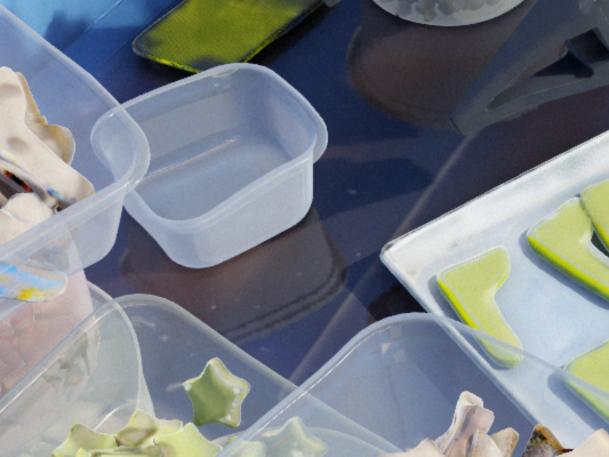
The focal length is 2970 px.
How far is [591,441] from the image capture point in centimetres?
97.7

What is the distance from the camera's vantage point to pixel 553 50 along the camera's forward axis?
4.594 feet

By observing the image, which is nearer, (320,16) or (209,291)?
(209,291)

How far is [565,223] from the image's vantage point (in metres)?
1.304

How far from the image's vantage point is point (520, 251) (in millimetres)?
1301

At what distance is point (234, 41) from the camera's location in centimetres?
142.0

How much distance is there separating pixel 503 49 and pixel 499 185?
9.8 cm

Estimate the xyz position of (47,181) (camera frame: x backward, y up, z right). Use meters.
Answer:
(-1.095, 0.017, -0.095)

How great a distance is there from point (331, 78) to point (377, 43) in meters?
0.031

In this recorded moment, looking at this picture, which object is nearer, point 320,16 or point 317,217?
point 317,217

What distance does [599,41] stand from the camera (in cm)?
124.7

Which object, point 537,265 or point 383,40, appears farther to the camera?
point 383,40

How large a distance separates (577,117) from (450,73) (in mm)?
69

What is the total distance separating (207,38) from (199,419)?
1.103 feet

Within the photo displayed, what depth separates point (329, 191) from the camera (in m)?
1.348

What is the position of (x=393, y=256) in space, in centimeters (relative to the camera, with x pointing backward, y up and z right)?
(-129.2, -1.2, 3.9)

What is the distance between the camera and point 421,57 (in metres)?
1.408

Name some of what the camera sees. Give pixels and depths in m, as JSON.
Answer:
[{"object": "small clear tub", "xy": [255, 145], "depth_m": 1.375}]
